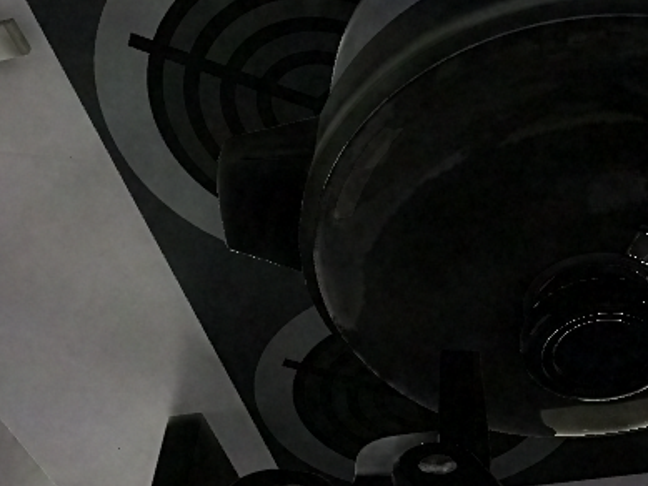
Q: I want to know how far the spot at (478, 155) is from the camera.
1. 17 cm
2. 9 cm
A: 1. 17 cm
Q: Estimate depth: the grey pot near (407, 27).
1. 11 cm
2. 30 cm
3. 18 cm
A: 3. 18 cm
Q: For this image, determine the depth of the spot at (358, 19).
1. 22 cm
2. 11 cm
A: 1. 22 cm
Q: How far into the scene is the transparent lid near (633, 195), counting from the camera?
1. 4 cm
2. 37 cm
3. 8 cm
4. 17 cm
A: 4. 17 cm
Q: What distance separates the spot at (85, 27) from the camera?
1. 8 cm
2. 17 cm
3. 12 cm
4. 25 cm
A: 4. 25 cm
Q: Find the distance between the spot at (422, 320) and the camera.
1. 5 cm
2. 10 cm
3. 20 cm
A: 3. 20 cm
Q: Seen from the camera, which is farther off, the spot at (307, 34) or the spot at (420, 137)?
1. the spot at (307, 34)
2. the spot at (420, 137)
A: 1. the spot at (307, 34)
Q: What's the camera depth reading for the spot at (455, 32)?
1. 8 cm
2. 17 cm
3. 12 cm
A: 2. 17 cm
